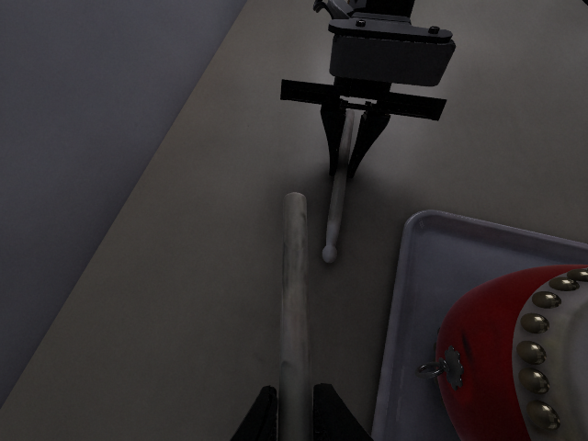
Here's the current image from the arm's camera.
Tell me which of the surface at [519, 87] and the surface at [559, 344] is more distant from the lens.
Answer:
the surface at [519, 87]
Camera distance of the drumstick at [291, 361]? I need it in cm.
Answer:
approximately 10 centimetres
distance camera the surface at [213, 175]
I need it in cm.
Answer:
approximately 30 centimetres
What's the distance from my viewpoint to the surface at [226, 126]? I need it in cm.
Answer:
approximately 35 centimetres
So how far away from us is the surface at [327, 70] in this picture? I need it in cm.
Answer:
approximately 40 centimetres
need distance the surface at [559, 344] to the drumstick at [291, 361]
I need it in cm.
Answer:
approximately 11 centimetres
